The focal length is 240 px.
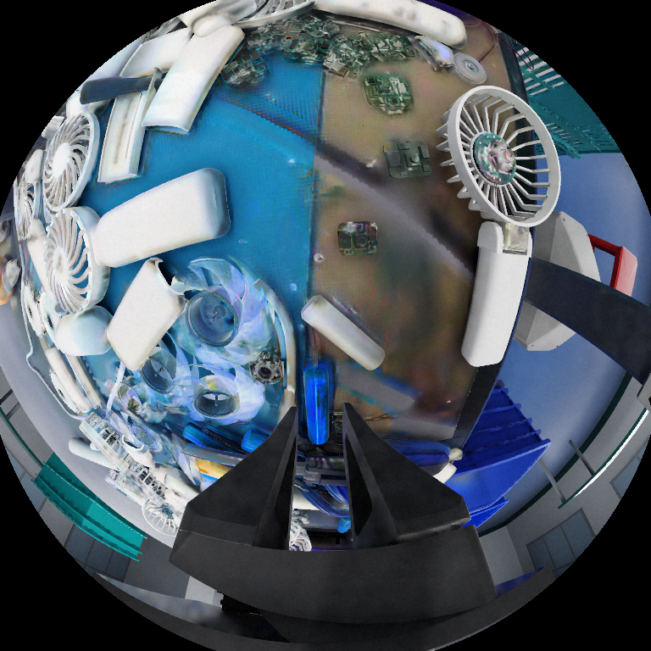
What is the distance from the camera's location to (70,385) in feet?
0.398

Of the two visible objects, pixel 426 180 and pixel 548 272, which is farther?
pixel 548 272

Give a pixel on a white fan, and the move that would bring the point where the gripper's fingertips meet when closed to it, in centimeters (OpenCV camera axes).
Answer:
[509, 244], offset (7.5, -7.6, -4.3)

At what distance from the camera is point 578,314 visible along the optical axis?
29.0 cm

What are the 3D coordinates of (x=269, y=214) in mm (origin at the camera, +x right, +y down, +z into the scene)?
(-22, -44, 86)

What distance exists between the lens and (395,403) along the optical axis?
12.9 cm

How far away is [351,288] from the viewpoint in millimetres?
101

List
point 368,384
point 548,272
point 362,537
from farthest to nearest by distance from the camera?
1. point 548,272
2. point 368,384
3. point 362,537

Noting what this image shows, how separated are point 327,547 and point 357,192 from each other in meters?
0.342

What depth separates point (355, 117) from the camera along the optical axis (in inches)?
2.72

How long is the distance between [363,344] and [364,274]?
30 millimetres

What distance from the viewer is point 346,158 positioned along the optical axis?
7.7 centimetres

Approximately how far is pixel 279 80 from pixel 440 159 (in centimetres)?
7.7

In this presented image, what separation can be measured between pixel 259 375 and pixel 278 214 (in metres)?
0.073

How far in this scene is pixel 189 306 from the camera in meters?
0.088

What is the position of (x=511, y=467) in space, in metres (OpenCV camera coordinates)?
(0.657, 0.502, 0.543)

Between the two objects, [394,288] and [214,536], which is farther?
[394,288]

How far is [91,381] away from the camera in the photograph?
0.400 feet
